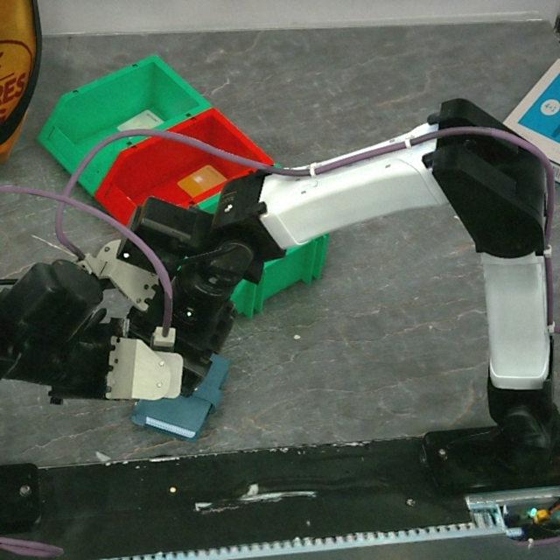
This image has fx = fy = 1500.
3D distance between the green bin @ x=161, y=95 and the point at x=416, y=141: 0.68 m
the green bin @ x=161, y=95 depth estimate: 1.92 m
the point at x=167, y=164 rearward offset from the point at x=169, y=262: 0.42 m
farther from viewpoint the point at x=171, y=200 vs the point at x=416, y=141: The point at x=171, y=200
